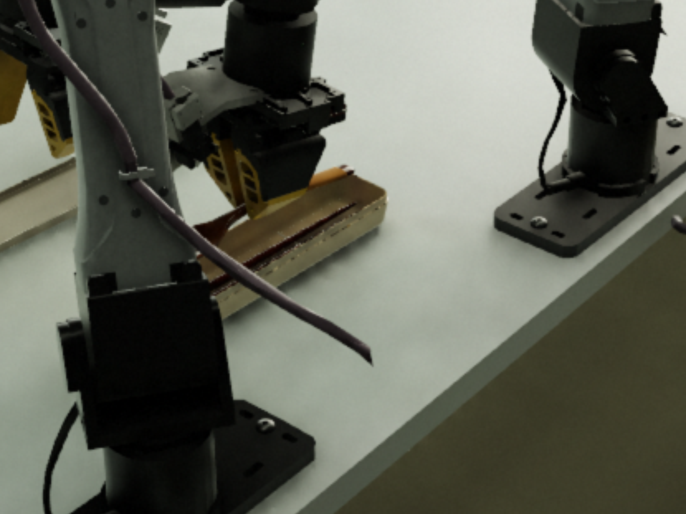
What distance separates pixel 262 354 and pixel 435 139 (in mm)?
289

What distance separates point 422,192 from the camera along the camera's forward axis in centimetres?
142.9

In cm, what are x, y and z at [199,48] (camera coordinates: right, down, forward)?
(-11.6, -16.8, 160.8)

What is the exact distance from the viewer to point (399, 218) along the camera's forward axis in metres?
1.401

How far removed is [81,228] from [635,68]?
43.8 centimetres

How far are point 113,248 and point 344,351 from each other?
10.19 inches

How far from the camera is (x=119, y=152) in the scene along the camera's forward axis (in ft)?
3.409

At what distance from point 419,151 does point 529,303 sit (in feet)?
0.669

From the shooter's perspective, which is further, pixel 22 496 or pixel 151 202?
pixel 22 496

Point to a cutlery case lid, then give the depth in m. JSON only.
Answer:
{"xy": [47, 187], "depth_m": 1.433}

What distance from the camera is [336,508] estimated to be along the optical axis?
118.7 cm

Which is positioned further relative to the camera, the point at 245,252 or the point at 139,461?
the point at 245,252

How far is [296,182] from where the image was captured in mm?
1293

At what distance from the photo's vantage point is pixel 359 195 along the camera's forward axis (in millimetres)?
1404

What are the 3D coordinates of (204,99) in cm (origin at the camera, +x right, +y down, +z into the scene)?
(-8.6, -9.7, 122.9)

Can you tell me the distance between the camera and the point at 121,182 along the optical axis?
3.447 ft

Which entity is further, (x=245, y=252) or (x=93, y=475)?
(x=245, y=252)

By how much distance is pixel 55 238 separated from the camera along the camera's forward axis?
4.540ft
